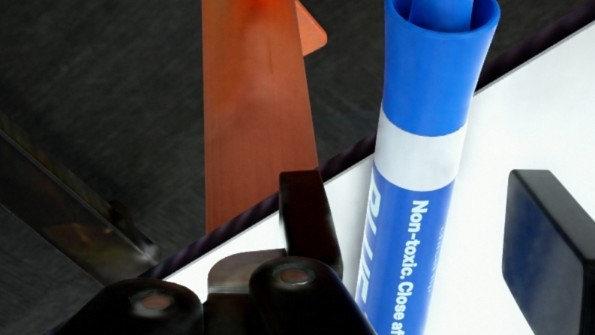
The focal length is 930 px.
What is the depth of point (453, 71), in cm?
15.3
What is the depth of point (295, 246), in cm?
13.6
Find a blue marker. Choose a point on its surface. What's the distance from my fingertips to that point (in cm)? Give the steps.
Where the fingertips would meet: at (408, 216), depth: about 16.9 cm
Blue marker: at (407, 170), depth: about 16.9 cm
Ahead = object depth - fingertip depth = 16.9 - 16.9 = 0.0 cm
Right of the fingertips: about 0.0 cm
Down from the fingertips: about -0.8 cm
Straight-line distance = sqrt(ahead^2 + right^2 + down^2) = sqrt(0.0^2 + 0.0^2 + (-0.8)^2) = 0.8 cm
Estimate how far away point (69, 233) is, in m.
0.996
